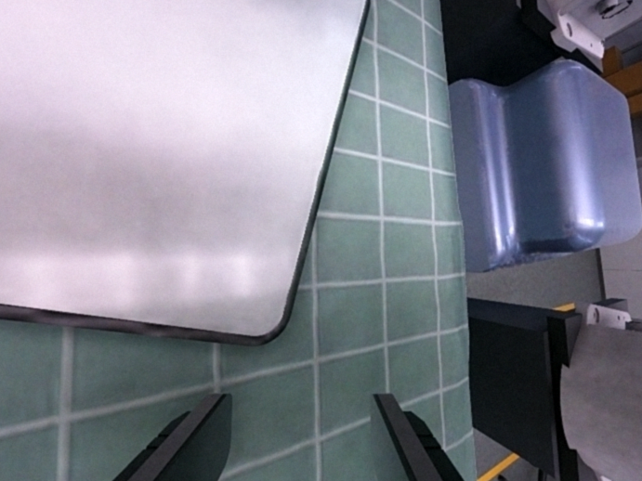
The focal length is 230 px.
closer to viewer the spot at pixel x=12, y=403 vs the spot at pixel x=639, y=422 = The spot at pixel x=12, y=403
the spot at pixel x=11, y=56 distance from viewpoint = 7.7 centimeters
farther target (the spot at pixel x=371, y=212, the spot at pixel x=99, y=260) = The spot at pixel x=371, y=212
